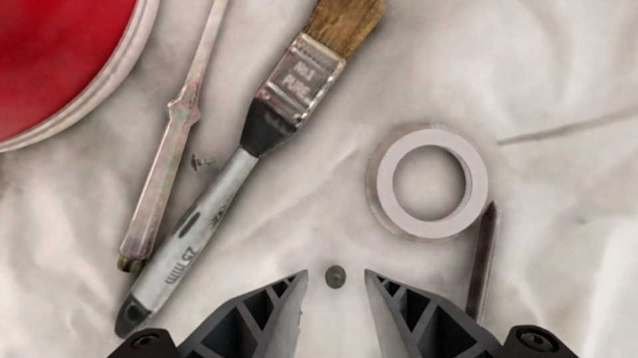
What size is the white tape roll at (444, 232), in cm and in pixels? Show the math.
Real span ≈ 4.7 cm
Opposite edges: (365, 183), (489, 183)
Apparent span = 489 − 365 = 124 px
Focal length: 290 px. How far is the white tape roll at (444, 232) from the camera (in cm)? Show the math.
Depth = focal length × real span / apparent span = 290 × 4.7 / 124 = 11.0 cm
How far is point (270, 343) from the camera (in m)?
0.061
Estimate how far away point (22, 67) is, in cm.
9.5
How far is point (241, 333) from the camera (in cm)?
7.2
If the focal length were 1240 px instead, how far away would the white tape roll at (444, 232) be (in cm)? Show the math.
Depth = focal length × real span / apparent span = 1240 × 4.7 / 124 = 47.0 cm
